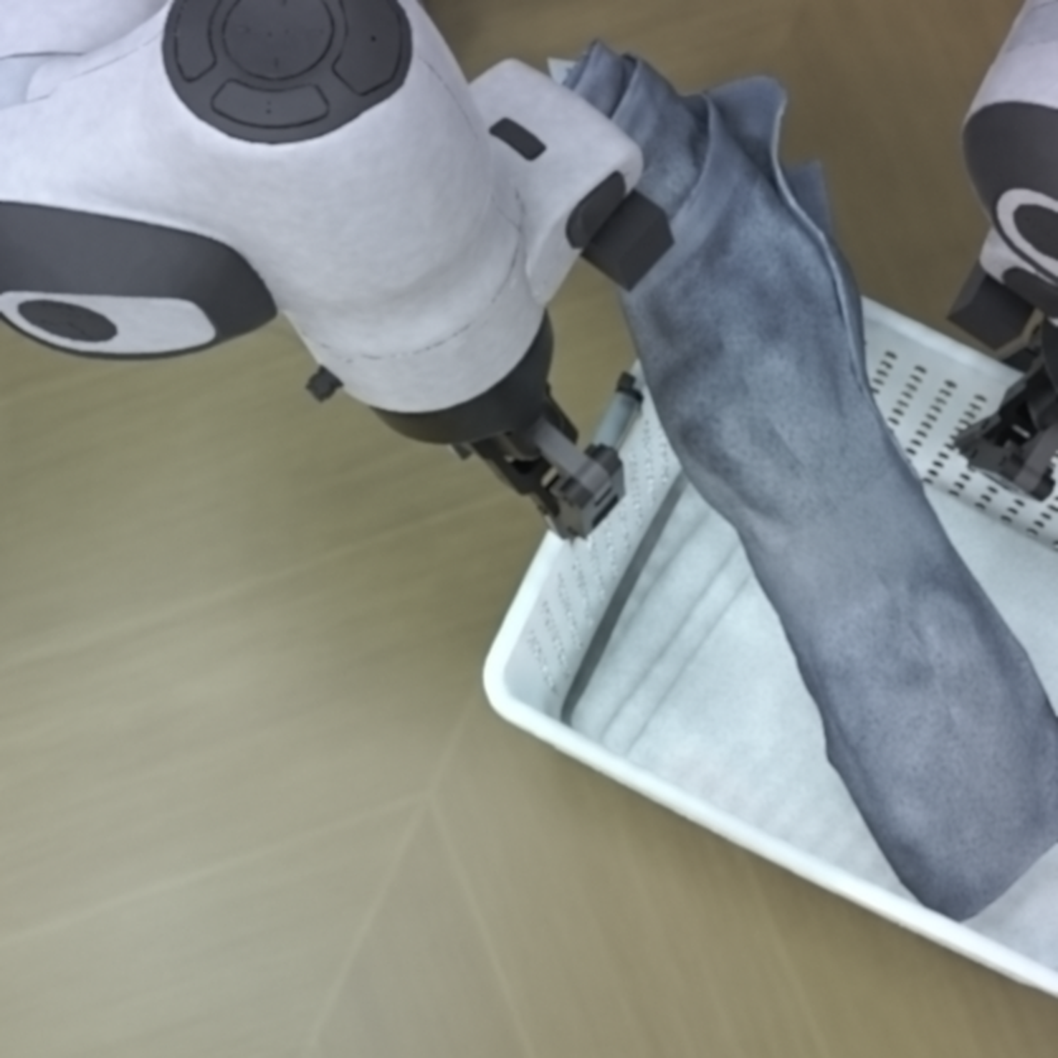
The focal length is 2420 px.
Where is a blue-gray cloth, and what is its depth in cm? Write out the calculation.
Pixel: (835, 491)
Opposite edges: (640, 57), (998, 898)
Size in pixels = sqrt((998 - 640)^2 + (898 - 57)^2) = 914 px
True size ≈ 41.9 cm
Distance from the camera = focal length * true size / size in pixels = 2420 * 41.9 / 914 = 110.9 cm
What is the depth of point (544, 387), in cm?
88.6
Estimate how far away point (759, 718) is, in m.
1.226
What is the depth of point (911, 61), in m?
1.388
